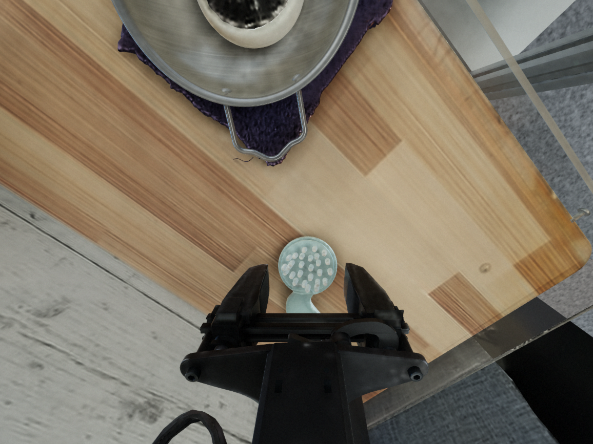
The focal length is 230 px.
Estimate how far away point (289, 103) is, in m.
0.129
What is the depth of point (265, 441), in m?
0.063
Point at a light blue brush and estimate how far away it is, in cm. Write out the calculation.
Pixel: (317, 265)
Opposite edges: (279, 274), (335, 274)
Size in the image = 335 - 279 = 56 px
True size ≈ 4.1 cm
Distance = focal length · true size / size in the image = 230 · 4.1 / 56 = 16.8 cm
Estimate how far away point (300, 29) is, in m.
0.114
